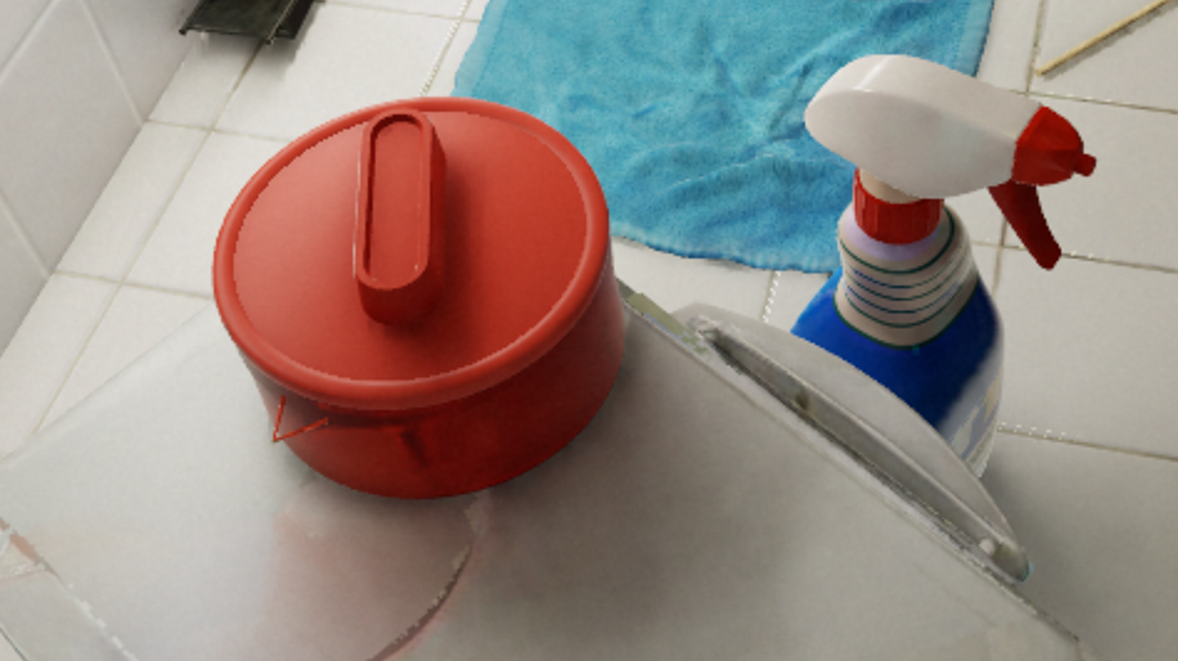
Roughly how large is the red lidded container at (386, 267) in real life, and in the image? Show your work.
True size ~ 12.2 cm
Opposite edges: (218, 317), (603, 189)
Size in the image = sqrt((603 - 218)**2 + (317 - 189)**2) = 406 px
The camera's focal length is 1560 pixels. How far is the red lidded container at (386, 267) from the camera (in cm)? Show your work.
Distance from the camera = focal length * true size / size in the image = 1560 * 12.2 / 406 = 46.9 cm
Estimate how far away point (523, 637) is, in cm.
46.0
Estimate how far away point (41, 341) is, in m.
0.788
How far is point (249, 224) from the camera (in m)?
0.487
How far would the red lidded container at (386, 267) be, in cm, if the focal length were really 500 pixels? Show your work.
Distance from the camera = focal length * true size / size in the image = 500 * 12.2 / 406 = 15.0 cm
